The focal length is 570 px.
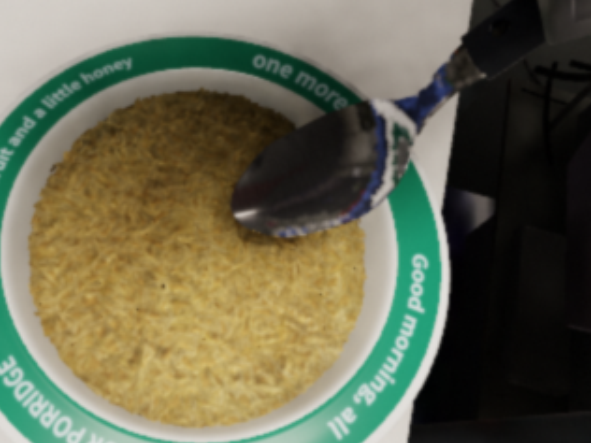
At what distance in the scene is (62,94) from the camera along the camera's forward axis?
0.635 ft

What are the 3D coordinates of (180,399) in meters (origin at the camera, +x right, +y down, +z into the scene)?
(-0.035, 0.054, 0.172)

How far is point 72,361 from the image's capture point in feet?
0.563

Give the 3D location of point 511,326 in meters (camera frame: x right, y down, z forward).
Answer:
(0.254, 0.124, 0.708)

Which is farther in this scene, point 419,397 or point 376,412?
point 419,397

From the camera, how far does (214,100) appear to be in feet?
0.706

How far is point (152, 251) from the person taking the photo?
191 mm

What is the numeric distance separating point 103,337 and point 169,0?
17.8 centimetres

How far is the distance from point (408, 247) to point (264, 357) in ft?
0.200

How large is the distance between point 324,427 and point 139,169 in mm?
107

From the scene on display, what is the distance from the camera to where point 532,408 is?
0.696 m

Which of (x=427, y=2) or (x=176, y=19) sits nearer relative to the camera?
(x=176, y=19)

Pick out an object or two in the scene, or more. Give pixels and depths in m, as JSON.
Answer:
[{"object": "green-rimmed bowl", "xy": [365, 406], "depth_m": 0.175}, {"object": "silver spoon", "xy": [365, 139], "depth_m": 0.169}]

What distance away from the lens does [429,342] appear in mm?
187

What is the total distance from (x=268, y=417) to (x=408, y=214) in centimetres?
8.3

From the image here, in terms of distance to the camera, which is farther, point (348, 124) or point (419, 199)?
point (419, 199)

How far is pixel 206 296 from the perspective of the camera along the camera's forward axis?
0.616 ft

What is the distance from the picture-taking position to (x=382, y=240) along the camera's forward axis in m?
0.202
